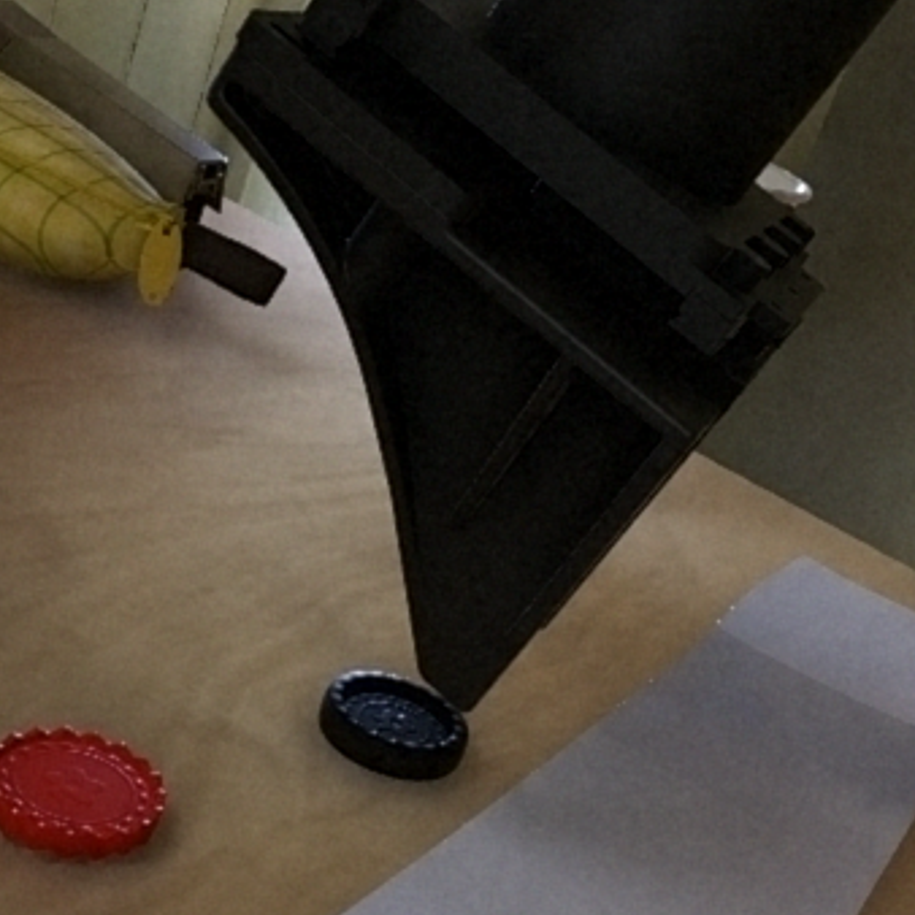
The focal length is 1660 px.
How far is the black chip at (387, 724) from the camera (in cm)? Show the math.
Real size ≈ 3.1 cm
Opposite edges: (322, 702), (465, 750)
Size in pixels = √((465 − 322)² + (750 − 702)²) = 151 px
Distance = focal length × real size ÷ size in pixels = 1660 × 3.1 ÷ 151 = 34.1 cm
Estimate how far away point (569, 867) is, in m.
0.325
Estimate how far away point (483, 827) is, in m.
0.327
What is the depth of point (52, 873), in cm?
27.4
